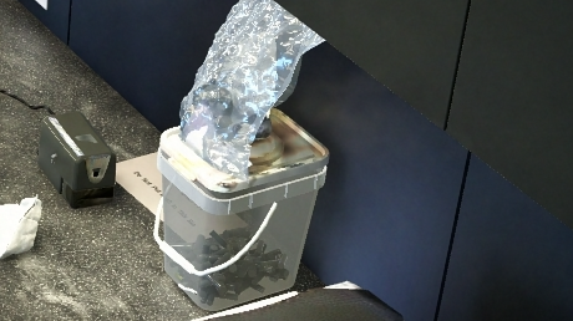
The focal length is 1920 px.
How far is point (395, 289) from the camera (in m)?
2.987
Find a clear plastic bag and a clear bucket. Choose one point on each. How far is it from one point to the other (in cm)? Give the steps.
Clear plastic bag: pixel (270, 50), depth: about 289.8 cm
Clear bucket: pixel (203, 244), depth: about 298.6 cm
Difference across the image: about 31.1 cm
Depth difference = 298.6 - 289.8 = 8.8 cm
Straight-line distance = sqrt(difference across the image^2 + depth difference^2) = sqrt(31.1^2 + 8.8^2) = 32.3 cm
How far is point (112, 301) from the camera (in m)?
3.054
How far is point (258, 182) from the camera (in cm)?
293.7
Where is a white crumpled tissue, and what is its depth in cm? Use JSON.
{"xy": [4, 228], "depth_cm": 313.9}
